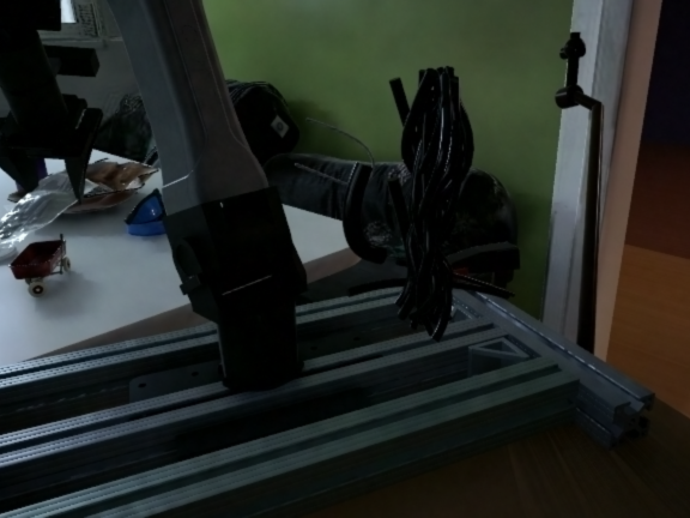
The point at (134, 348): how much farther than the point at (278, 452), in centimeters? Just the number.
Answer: 13.2
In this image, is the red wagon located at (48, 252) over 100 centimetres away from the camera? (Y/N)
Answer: N.
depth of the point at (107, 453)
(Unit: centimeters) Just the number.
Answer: 38.5
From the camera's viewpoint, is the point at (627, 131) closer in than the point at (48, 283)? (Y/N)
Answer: N.
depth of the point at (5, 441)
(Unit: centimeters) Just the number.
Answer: 38.6
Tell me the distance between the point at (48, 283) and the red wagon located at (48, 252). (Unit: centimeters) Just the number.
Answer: 6.4
